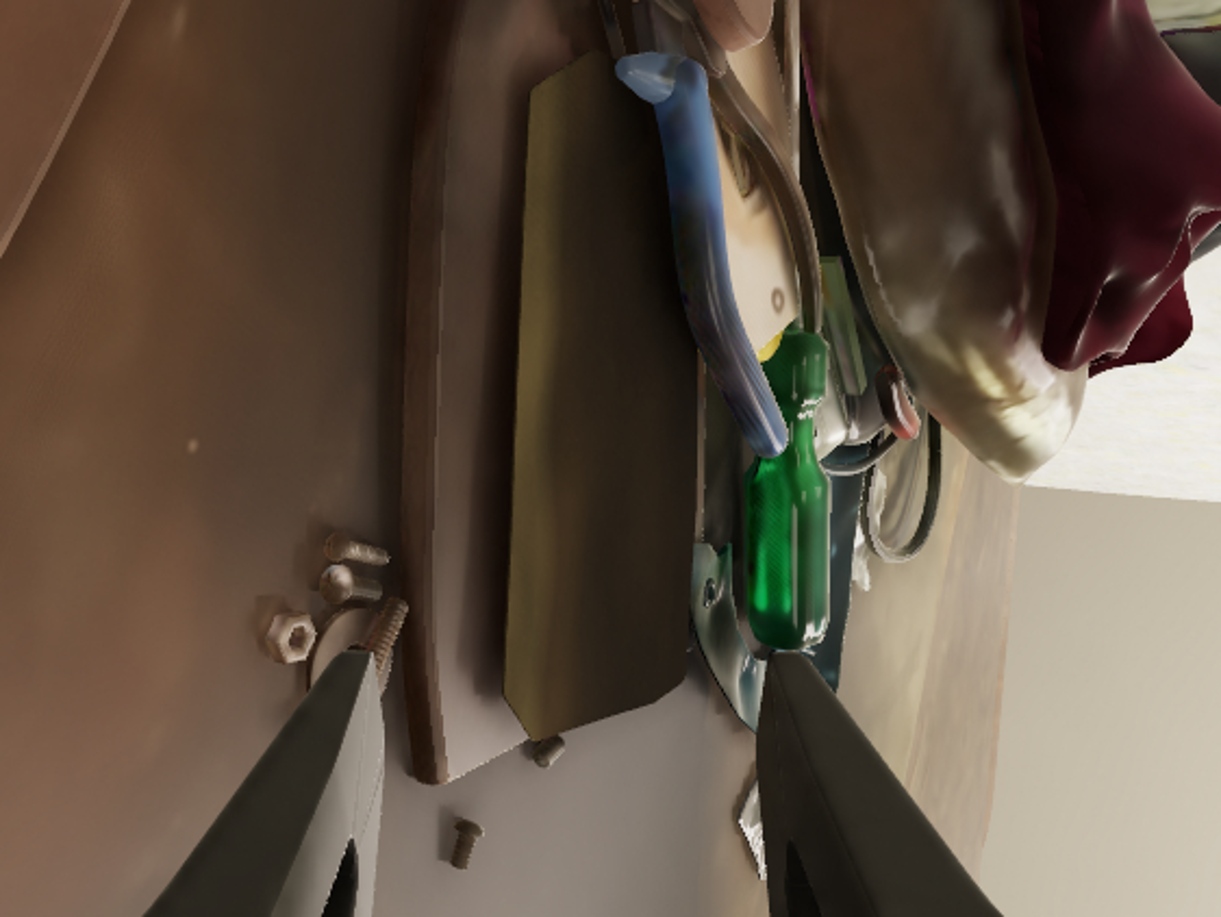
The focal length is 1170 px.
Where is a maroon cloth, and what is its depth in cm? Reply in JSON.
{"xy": [1126, 296], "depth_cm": 36.9}
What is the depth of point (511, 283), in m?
0.262
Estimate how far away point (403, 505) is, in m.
0.244
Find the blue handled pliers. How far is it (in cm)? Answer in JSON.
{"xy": [696, 59], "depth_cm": 29.2}
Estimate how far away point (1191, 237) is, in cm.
39.6
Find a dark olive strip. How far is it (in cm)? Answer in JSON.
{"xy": [633, 374], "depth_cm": 28.4}
